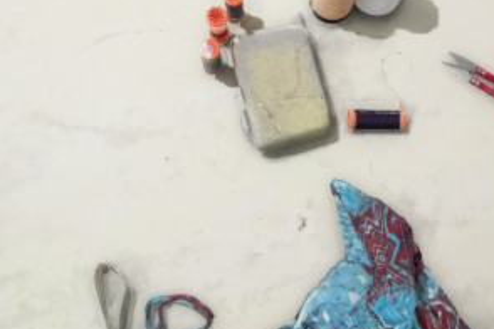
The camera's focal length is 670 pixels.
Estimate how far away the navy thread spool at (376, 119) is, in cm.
67.0
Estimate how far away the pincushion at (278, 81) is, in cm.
65.3
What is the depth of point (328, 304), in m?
0.618
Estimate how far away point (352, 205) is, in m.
0.645
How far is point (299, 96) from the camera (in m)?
0.643
